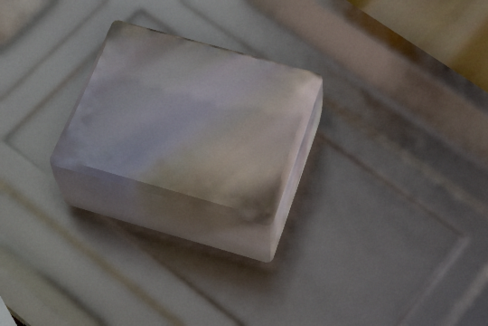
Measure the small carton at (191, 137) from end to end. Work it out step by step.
True size ≈ 9.9 cm
Edges: (75, 104), (302, 170)
Apparent size = sqrt((302 - 75)^2 + (170 - 104)^2) = 236 px
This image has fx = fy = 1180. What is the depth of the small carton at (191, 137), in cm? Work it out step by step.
Distance = focal length * true size / apparent size = 1180 * 9.9 / 236 = 49.5 cm
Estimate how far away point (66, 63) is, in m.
0.552
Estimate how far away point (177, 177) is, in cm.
47.8
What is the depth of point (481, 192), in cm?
52.5
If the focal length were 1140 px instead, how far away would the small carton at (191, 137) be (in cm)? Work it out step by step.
Distance = focal length * true size / apparent size = 1140 * 9.9 / 236 = 47.8 cm
